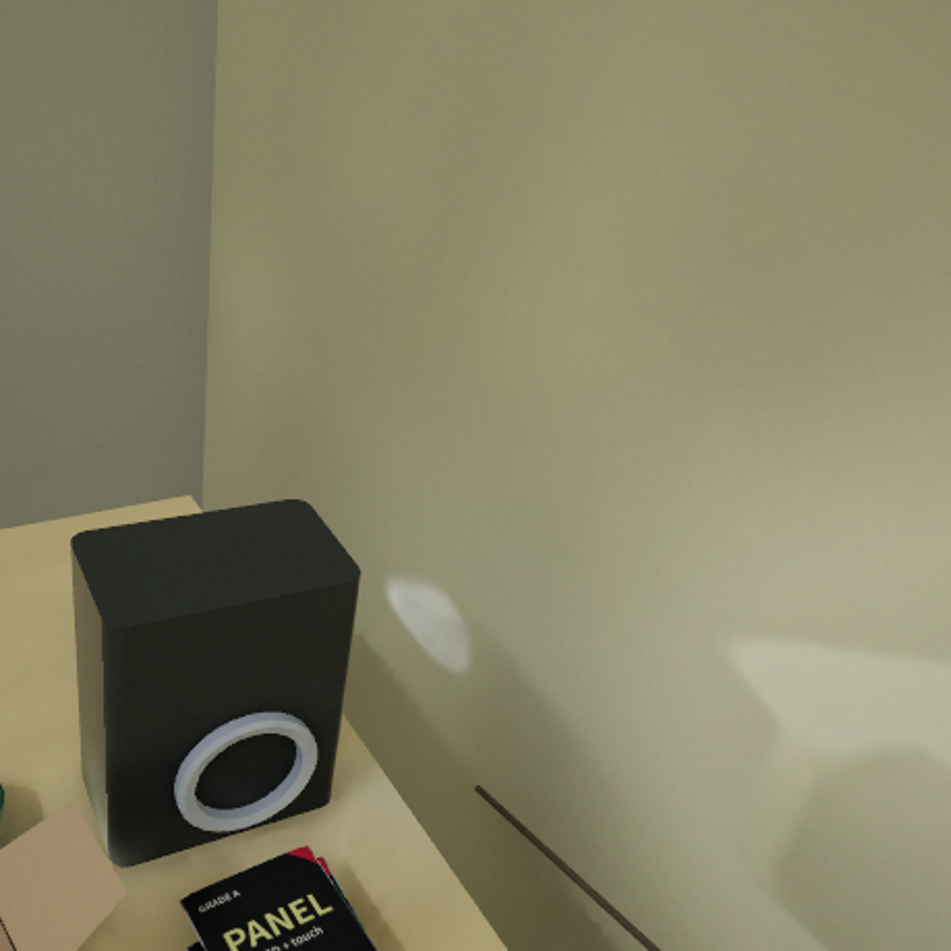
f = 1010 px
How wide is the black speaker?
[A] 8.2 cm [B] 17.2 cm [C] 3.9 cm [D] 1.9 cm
B
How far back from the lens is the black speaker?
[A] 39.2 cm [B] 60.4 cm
B
